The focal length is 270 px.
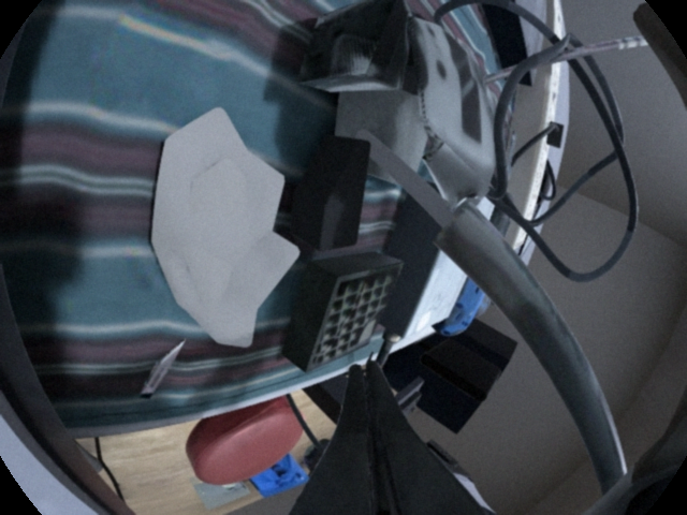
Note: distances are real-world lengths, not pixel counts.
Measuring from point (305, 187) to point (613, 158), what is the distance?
0.170 meters

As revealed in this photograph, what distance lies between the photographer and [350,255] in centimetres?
15.1

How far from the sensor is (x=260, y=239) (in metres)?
0.098

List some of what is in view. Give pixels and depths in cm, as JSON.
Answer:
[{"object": "coiled dark grey cable", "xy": [502, 106], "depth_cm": 8.4}, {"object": "grey soldering stand", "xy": [422, 84], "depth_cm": 6.5}, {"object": "black grid block", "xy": [335, 328], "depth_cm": 13.6}, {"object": "flat white sheet", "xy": [227, 265], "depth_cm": 9.4}, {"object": "loose steel blade", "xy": [161, 371], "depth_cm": 9.4}, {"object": "grey soldering iron", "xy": [500, 276], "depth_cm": 7.8}]

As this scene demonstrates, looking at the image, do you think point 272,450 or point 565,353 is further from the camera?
point 272,450

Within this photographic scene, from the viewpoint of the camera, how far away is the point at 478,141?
0.087 m

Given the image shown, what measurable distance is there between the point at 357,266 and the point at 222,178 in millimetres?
79

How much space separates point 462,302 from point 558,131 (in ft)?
0.843

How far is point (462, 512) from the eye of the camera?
33 millimetres

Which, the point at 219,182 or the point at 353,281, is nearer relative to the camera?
the point at 219,182

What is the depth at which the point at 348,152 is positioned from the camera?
9.7 centimetres

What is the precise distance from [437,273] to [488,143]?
9.0 centimetres

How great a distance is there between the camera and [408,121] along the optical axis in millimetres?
128

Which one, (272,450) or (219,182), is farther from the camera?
(272,450)

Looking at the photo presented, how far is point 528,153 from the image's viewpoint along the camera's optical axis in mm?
263

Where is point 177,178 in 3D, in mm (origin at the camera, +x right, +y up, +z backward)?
(-51, 24, -72)

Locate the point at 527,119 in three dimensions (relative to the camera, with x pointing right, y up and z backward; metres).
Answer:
(0.226, 0.170, -0.253)

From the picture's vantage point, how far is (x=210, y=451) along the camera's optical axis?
1.378 ft
